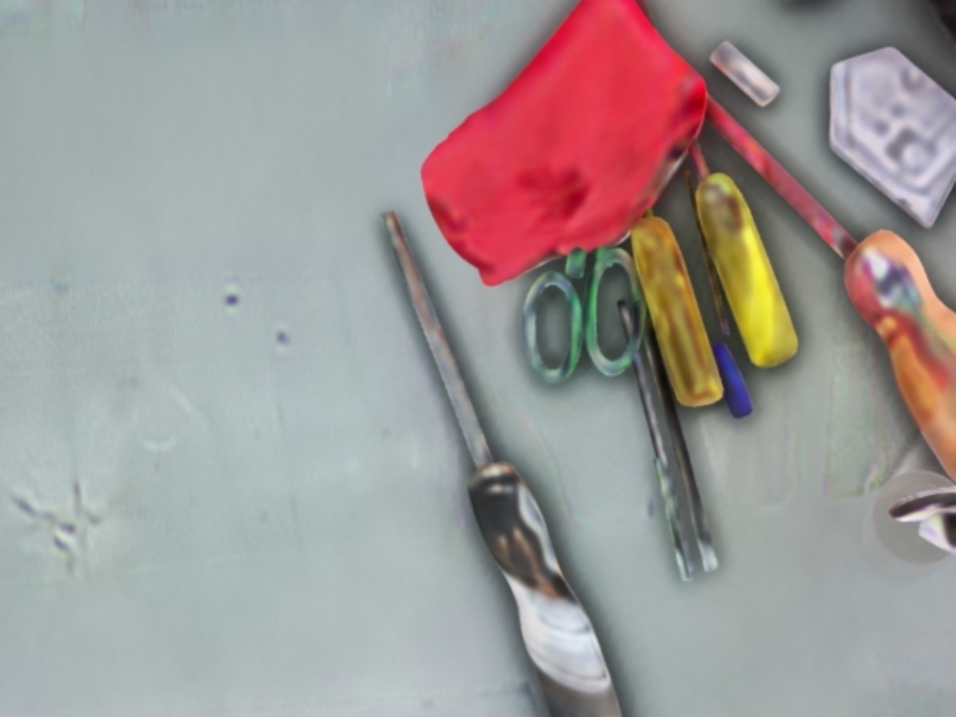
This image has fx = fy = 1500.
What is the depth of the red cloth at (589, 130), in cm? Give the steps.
True size ~ 12.3 cm
Edges: (465, 260), (669, 47)
Size in the image = sqrt((669 - 465)**2 + (260 - 47)**2) = 295 px
Depth = focal length * true size / size in the image = 1500 * 12.3 / 295 = 62.5 cm
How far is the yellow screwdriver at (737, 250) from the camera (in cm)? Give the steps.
True size ~ 2.0 cm
Edges: (712, 260), (761, 242)
Size in the image = sqrt((761 - 712)**2 + (260 - 242)**2) = 52 px
Depth = focal length * true size / size in the image = 1500 * 2.0 / 52 = 57.7 cm
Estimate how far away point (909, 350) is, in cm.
57.3
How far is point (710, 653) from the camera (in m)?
0.59
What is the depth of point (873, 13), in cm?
63.0
